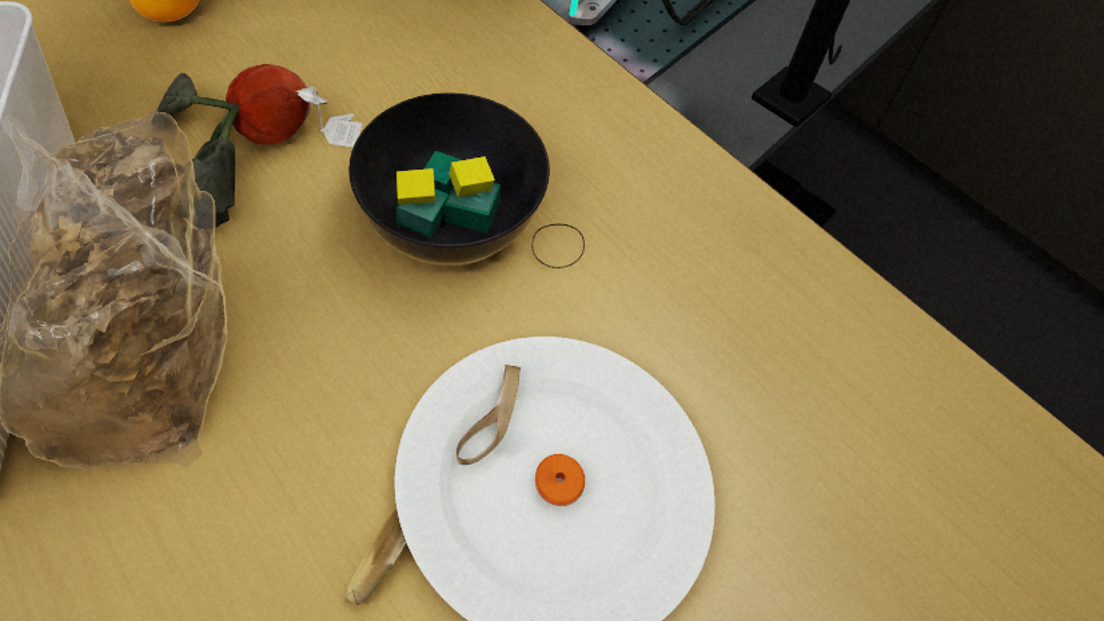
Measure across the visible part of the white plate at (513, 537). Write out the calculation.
Physical size ≈ 22.5 cm
Edges: (438, 378), (672, 611)
Size in the image = sqrt((672 - 438)^2 + (611 - 378)^2) = 330 px
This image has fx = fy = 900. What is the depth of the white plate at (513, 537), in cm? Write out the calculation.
Distance from the camera = focal length * physical size / size in the image = 900 * 22.5 / 330 = 61.4 cm
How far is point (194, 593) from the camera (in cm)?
60.9
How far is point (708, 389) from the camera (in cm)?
70.5
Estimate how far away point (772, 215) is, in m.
0.813
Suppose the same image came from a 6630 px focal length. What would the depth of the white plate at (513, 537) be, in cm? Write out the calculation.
Distance from the camera = focal length * physical size / size in the image = 6630 * 22.5 / 330 = 452.0 cm
